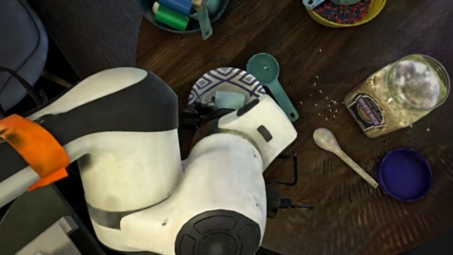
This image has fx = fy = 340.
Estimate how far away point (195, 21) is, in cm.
69.3
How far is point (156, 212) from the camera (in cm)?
29.8
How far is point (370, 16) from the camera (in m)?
0.650
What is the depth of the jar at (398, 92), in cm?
54.0
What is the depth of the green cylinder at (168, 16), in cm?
61.8
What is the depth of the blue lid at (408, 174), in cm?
61.3
